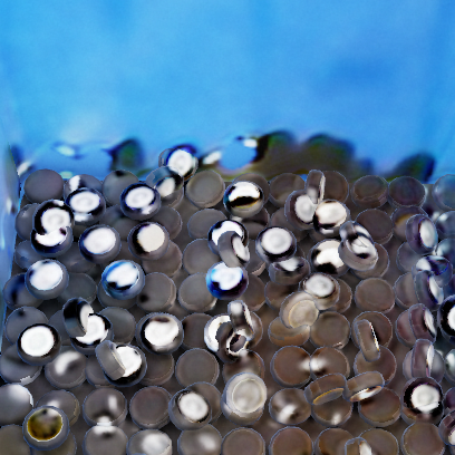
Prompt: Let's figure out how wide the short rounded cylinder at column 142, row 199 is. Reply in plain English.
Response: Just about 1.3 inches.

